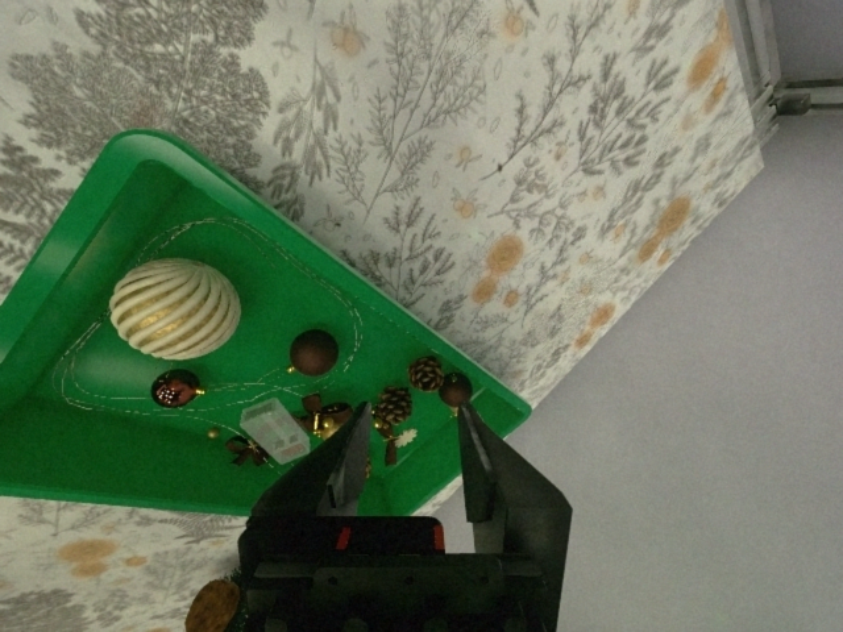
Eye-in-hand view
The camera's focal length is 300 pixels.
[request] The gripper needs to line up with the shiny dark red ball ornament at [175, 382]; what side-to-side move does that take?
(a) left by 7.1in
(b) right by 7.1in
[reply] a
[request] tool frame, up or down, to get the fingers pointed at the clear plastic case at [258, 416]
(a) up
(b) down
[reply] b
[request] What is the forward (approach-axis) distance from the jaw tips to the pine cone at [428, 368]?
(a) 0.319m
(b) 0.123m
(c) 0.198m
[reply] b
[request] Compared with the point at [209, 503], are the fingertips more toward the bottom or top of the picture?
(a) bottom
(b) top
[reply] b
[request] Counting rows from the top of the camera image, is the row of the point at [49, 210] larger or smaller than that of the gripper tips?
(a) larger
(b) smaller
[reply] b
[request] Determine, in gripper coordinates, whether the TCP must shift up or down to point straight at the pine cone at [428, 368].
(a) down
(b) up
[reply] a
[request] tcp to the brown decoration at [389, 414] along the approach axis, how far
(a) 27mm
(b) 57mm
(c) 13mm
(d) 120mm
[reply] d
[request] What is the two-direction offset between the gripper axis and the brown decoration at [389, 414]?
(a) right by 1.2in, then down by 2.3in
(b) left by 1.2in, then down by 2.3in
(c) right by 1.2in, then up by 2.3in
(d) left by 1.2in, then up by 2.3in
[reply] b
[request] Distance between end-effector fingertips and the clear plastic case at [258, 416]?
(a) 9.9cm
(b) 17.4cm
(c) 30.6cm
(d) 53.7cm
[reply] b
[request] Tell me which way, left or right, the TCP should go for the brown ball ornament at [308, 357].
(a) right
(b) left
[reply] b
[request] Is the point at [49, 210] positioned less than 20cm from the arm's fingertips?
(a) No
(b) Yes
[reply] a
